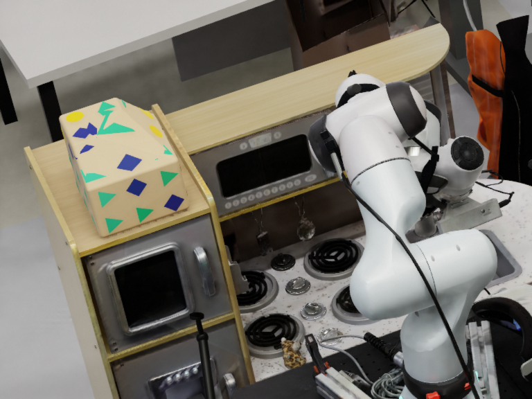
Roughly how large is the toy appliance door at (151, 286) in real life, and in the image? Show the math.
Actual size ≈ 24.8 cm
Edge pixels: (97, 305), (220, 262)
Apparent size = √((220 − 97)² + (305 − 262)²) = 130 px
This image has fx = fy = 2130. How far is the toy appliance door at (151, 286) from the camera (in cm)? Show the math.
Depth = focal length × actual size ÷ apparent size = 2130 × 24.8 ÷ 130 = 406.3 cm
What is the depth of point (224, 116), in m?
4.27
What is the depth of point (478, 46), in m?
4.88
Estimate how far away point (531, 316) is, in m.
3.81
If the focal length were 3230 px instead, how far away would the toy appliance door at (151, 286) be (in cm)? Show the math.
Depth = focal length × actual size ÷ apparent size = 3230 × 24.8 ÷ 130 = 616.2 cm
